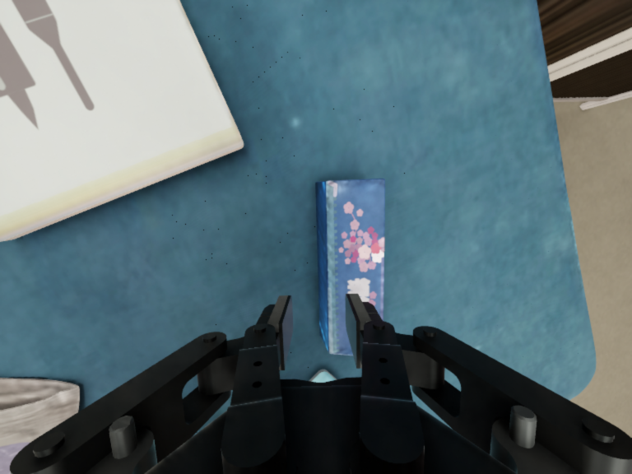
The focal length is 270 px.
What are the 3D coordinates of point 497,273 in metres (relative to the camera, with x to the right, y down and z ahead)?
(0.215, 0.043, 0.318)

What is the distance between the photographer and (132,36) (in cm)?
17.7

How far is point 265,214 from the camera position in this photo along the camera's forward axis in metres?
0.257

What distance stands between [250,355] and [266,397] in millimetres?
20

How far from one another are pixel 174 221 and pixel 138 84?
0.356 ft

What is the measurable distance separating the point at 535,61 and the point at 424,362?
35.8 cm

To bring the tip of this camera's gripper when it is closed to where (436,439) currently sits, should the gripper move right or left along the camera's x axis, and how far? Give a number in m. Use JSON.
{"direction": "right", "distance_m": 0.025}

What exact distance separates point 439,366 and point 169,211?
237 millimetres

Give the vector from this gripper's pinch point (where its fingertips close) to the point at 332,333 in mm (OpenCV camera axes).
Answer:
(14, 46, 99)

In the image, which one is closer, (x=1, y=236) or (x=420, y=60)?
(x=1, y=236)

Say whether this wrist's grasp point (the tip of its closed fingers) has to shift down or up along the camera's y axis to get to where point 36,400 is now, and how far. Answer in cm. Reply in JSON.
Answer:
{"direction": "down", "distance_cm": 10.2}

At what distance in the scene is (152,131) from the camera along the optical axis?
0.187 meters

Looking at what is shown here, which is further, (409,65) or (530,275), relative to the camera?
(530,275)

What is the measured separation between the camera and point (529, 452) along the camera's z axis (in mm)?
63

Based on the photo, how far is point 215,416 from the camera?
277 mm

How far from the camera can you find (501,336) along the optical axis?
0.333 m

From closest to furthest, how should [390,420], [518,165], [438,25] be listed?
[390,420] → [438,25] → [518,165]

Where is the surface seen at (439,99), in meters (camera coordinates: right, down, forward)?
(0.125, -0.139, 0.273)

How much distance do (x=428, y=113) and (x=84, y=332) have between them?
1.270 ft

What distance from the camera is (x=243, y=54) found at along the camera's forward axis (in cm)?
23.3

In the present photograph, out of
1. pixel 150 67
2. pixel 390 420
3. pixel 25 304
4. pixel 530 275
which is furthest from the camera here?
pixel 530 275

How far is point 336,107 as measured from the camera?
0.837ft

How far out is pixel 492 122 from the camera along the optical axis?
28.8 centimetres

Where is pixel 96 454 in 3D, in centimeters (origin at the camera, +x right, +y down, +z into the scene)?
(-5.1, 5.1, 6.2)

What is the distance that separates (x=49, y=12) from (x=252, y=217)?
183 mm

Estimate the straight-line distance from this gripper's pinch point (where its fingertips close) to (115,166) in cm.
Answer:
17.2

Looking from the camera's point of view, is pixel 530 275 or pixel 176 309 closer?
pixel 176 309
